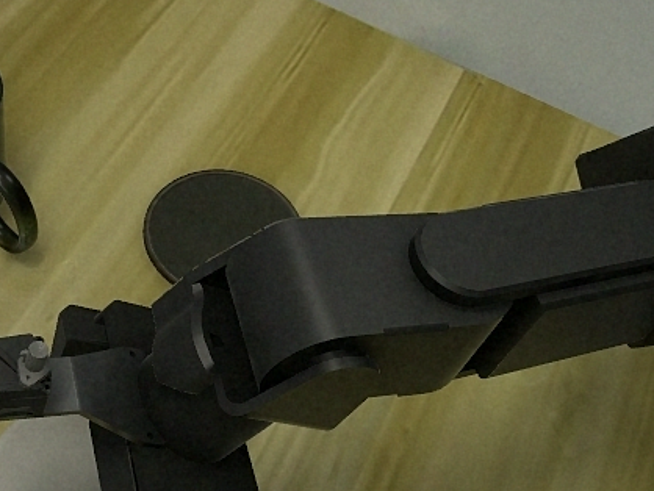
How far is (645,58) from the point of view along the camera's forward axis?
836 mm

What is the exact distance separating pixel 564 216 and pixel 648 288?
51 mm

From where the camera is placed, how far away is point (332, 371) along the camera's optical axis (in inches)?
16.37

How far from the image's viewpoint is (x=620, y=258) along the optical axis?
1.547ft

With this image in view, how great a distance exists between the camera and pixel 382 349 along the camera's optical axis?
0.432 meters

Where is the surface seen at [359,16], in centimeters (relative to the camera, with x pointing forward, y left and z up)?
(92.7, -2.7, 19.5)

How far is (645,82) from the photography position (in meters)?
0.851

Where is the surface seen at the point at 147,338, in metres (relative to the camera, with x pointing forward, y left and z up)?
(0.496, 0.082, -0.042)

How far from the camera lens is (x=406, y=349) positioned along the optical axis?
438 millimetres

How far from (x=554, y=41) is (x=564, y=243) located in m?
0.432

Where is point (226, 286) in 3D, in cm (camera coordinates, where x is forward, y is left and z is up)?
(47.1, 4.4, -1.8)

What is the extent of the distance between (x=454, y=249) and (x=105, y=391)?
0.512 feet

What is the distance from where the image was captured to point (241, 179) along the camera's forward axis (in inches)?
30.21

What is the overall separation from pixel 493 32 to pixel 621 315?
43.1cm

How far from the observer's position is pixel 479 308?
44.4cm

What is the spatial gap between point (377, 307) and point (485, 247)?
56 millimetres

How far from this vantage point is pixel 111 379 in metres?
0.459
